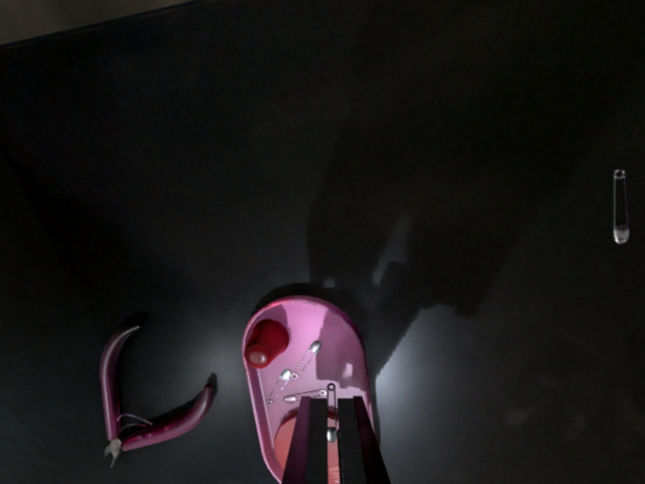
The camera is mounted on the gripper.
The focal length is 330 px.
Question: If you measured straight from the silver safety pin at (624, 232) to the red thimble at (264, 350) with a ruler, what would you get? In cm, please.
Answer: 15.7 centimetres

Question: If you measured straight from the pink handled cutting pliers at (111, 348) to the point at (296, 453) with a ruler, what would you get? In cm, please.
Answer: 13.3 centimetres

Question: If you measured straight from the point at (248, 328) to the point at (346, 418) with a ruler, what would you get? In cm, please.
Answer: 6.4 centimetres

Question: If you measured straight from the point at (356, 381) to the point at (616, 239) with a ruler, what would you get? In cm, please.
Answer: 12.9 centimetres

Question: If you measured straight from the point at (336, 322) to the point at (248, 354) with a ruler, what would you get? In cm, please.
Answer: 4.5 centimetres

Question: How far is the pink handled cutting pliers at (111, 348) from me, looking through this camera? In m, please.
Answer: 0.189 metres

